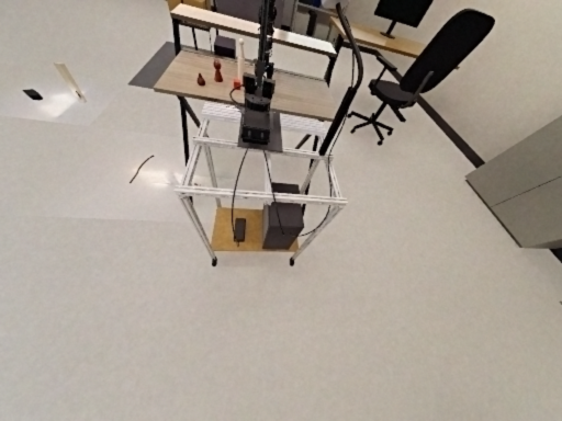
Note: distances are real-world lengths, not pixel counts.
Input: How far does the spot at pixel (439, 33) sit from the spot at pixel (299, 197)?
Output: 74.1 inches
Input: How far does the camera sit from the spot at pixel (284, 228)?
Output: 29.1 inches
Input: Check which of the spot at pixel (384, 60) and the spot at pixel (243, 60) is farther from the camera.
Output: the spot at pixel (384, 60)
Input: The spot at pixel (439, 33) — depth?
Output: 50.0 inches
